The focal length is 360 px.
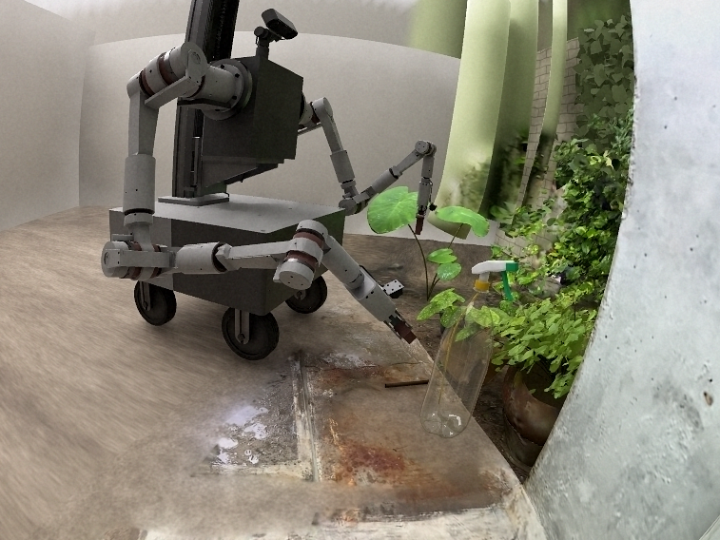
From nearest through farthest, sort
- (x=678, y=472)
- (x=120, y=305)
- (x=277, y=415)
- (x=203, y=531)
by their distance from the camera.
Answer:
(x=678, y=472) < (x=203, y=531) < (x=277, y=415) < (x=120, y=305)

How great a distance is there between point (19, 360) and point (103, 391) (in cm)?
35.0

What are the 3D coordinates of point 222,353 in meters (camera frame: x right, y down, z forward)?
(-0.394, 0.237, 0.963)

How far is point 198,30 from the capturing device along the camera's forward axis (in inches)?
34.10

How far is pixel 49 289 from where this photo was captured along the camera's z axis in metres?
1.132

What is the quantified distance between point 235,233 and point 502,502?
0.795m

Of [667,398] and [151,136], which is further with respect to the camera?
[151,136]

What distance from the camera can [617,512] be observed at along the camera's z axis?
1.100 feet

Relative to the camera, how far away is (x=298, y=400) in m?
0.817

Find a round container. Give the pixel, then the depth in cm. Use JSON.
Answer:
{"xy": [524, 448], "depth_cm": 73.9}

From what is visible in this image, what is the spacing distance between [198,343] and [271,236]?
18.56 inches

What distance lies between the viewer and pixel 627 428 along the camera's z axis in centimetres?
37.4

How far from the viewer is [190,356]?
91.8cm

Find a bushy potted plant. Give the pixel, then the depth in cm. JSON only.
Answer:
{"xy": [538, 406], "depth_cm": 68.5}

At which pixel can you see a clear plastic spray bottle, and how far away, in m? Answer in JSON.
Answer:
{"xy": [451, 358], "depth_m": 0.689}

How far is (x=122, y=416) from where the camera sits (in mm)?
628

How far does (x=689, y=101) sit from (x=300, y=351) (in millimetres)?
1069

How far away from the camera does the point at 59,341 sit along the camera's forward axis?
0.821 m

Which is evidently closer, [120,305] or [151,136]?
[151,136]

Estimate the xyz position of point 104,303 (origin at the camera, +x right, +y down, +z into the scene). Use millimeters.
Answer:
(-959, 117, 1114)
